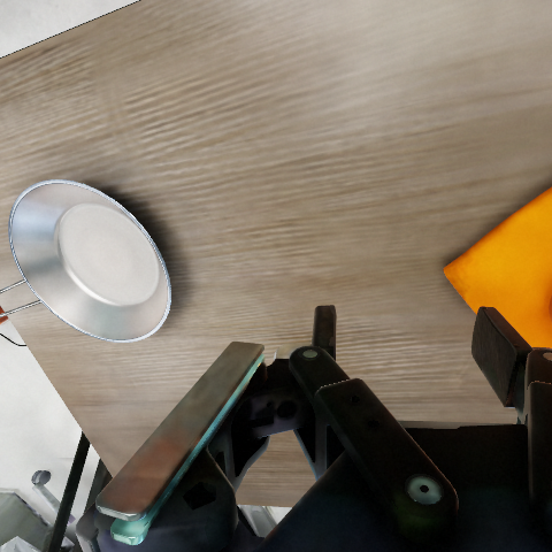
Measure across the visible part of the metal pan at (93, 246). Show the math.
Physical size ≈ 12.9 cm
Opposite edges: (10, 244), (169, 278)
Size in pixels = √((169 - 10)² + (278 - 244)²) = 163 px
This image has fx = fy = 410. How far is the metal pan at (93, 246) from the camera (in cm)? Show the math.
Distance = focal length · physical size / size in pixels = 410 · 12.9 / 163 = 32.4 cm
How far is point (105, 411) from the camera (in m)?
0.43
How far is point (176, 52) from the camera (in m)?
0.25
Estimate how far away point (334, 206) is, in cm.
27.0
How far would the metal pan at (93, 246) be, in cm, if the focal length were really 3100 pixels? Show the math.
Distance = focal length · physical size / size in pixels = 3100 · 12.9 / 163 = 245.3 cm
